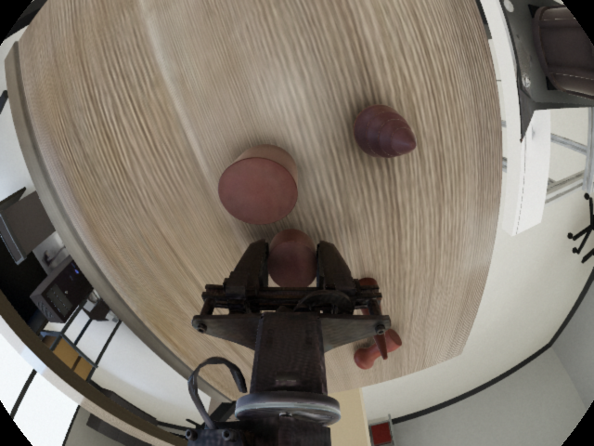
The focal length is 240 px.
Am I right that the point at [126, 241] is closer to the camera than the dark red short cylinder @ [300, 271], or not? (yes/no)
No.
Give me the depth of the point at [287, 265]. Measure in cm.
15.4 cm.
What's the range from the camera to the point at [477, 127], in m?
0.133 m.
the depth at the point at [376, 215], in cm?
16.8 cm.
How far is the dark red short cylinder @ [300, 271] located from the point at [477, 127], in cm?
17.1 cm.
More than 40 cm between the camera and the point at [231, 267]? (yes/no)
No.
